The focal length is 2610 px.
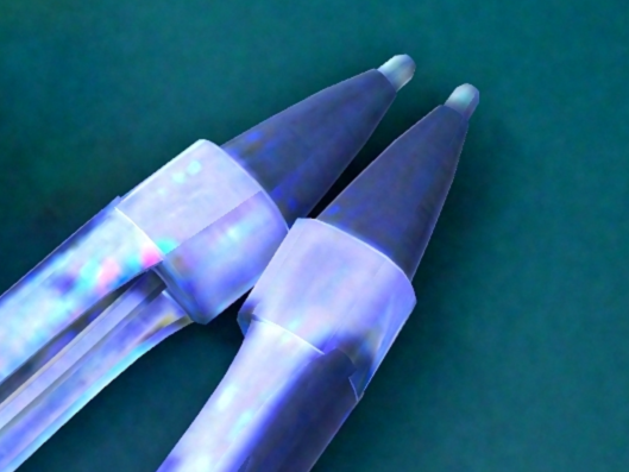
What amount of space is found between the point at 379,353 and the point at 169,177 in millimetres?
41

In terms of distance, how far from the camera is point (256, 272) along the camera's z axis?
39.1 cm

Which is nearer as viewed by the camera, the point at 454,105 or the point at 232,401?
the point at 232,401

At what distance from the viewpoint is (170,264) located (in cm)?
38.1

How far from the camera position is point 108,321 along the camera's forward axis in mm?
388

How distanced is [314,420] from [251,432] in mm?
11

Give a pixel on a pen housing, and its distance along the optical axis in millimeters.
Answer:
[294,363], 373 millimeters

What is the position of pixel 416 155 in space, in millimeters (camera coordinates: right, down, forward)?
(15, -12, 390)

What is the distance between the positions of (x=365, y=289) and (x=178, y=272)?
2.8 centimetres

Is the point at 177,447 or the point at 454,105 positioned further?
the point at 454,105

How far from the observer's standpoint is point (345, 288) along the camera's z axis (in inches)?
14.86

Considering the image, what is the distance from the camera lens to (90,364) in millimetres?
397

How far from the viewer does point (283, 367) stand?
0.37m

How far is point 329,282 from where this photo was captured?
37.8 cm

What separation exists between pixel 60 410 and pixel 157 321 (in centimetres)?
2.0

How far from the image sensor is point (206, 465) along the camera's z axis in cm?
36.7

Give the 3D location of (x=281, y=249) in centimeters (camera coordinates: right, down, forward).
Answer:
(-0.5, 0.2, 38.5)
